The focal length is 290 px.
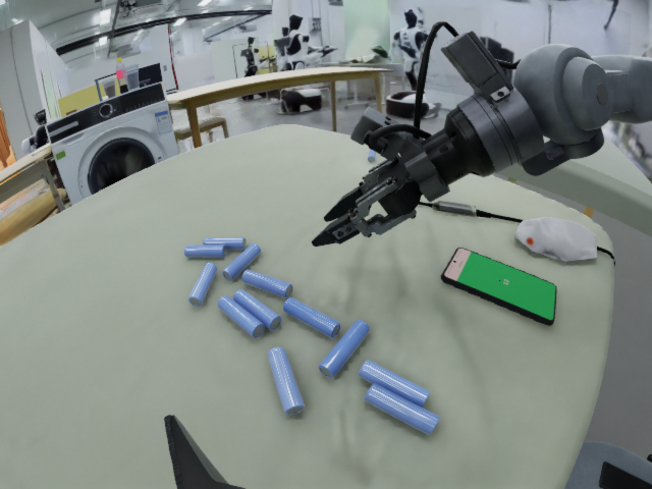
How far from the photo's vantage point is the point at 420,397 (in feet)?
0.693

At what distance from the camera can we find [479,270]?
0.344 m

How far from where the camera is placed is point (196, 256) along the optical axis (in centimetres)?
40.1

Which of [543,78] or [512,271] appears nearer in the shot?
[543,78]

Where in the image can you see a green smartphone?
(493, 283)

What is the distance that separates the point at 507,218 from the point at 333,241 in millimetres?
352

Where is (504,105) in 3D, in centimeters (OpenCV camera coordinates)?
(14.4, -11.2, 18.7)

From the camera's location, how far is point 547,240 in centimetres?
37.0

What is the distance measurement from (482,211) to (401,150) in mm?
307

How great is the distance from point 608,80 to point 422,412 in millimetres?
321

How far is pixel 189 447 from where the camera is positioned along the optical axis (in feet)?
0.159

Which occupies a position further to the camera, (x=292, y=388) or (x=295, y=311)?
(x=295, y=311)

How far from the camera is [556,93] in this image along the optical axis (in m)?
0.158

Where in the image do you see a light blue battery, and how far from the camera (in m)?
(381, 374), 0.233 m

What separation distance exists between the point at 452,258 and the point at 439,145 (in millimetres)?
184

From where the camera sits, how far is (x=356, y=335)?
270mm

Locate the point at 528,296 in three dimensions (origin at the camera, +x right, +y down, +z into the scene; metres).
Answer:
(0.250, 0.065, 0.298)

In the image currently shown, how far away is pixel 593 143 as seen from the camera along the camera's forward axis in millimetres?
174

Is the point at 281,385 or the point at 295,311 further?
the point at 295,311
